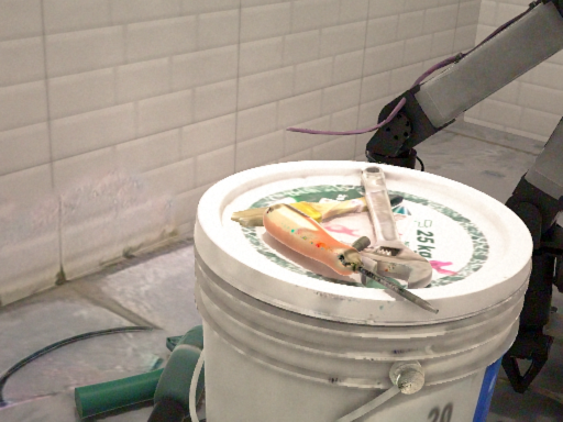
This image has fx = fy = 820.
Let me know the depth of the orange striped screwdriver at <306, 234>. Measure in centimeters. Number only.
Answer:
67.8
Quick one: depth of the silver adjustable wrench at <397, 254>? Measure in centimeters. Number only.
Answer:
69.0
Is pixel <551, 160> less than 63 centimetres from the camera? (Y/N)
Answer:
N.
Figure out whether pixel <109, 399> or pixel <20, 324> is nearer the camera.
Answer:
pixel <109, 399>
